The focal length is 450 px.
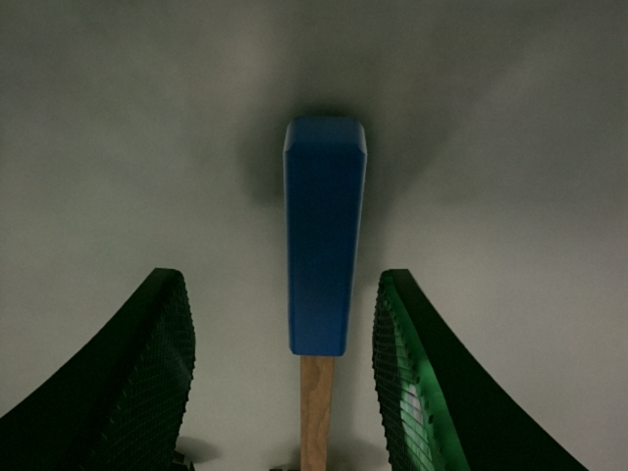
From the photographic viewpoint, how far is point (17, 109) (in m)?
0.10

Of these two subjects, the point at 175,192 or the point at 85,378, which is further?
the point at 175,192

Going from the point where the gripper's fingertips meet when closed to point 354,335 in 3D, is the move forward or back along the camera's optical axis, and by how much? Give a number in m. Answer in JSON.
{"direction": "forward", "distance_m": 0.054}

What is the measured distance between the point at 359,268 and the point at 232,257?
0.04 m

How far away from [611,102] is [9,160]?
0.437ft

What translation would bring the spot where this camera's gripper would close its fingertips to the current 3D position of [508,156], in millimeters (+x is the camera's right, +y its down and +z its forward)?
(50, -34, 4)

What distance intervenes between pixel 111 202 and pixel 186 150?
0.090 ft

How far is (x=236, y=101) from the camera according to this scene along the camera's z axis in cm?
9.4

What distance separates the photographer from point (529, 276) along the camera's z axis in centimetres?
12.8

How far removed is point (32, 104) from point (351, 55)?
0.223 feet

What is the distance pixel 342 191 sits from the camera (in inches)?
3.45

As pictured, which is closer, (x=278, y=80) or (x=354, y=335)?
(x=278, y=80)

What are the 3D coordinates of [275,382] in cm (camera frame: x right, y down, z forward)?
(-1.5, 5.7, 17.5)

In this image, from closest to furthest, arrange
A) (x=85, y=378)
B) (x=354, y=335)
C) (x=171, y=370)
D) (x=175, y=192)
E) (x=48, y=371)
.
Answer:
(x=85, y=378), (x=171, y=370), (x=175, y=192), (x=354, y=335), (x=48, y=371)

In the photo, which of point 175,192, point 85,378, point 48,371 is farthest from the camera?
point 48,371

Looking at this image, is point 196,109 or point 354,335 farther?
point 354,335

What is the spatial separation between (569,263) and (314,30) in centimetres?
9.3

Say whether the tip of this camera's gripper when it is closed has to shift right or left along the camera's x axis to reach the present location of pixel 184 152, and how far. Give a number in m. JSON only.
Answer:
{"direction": "left", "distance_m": 0.023}

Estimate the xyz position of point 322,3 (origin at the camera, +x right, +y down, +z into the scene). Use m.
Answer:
(0.001, -0.041, 0.080)

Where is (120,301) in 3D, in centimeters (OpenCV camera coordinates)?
(-6.1, 2.1, 14.2)

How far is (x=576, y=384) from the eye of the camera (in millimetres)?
169

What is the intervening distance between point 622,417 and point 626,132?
0.480ft

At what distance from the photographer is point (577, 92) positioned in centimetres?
9.0

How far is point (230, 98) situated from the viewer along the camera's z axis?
0.09 meters

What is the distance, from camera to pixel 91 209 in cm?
11.6

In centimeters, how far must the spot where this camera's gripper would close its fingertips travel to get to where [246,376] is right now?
8.6

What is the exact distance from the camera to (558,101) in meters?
0.09
